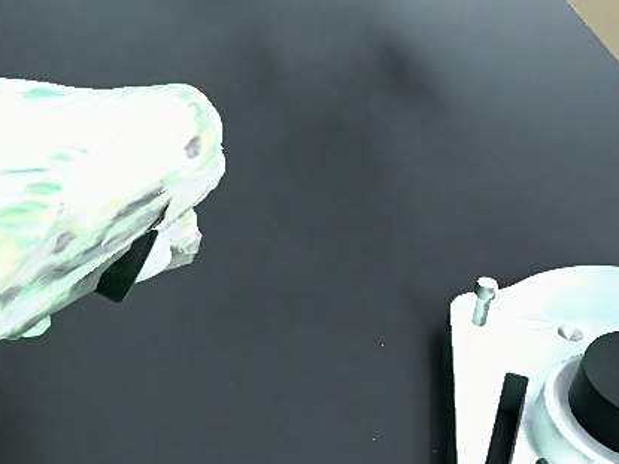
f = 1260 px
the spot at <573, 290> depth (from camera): 65.4 centimetres
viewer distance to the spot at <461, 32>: 96.1 centimetres
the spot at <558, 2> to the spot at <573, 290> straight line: 44.0 centimetres
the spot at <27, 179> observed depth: 38.2 centimetres
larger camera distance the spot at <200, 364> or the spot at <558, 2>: the spot at <558, 2>
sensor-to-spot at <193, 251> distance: 46.9 centimetres
